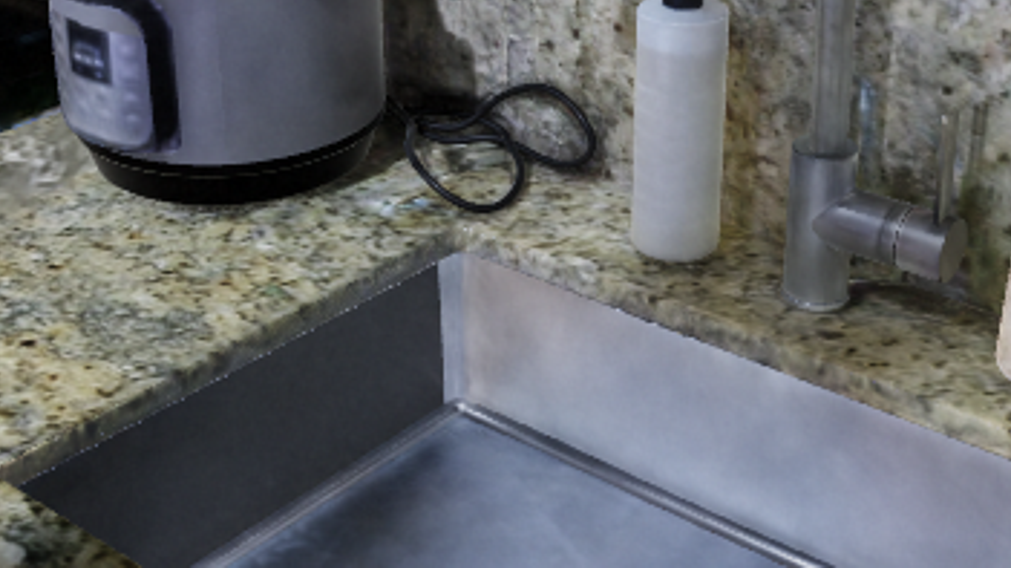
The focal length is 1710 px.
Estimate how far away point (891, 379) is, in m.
1.05
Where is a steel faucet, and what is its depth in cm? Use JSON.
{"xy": [816, 194], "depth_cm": 109.4}
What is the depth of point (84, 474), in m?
1.02
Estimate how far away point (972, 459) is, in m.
1.02
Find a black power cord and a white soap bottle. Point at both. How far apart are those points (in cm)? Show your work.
Black power cord: pixel (410, 119), depth ~ 135.1 cm
White soap bottle: pixel (669, 119), depth ~ 114.1 cm
Difference across the image ~ 19.0 cm
Depth difference = 135.1 - 114.1 = 21.0 cm
Distance = sqrt(difference across the image**2 + depth difference**2) = sqrt(19.0**2 + 21.0**2) = 28.3 cm
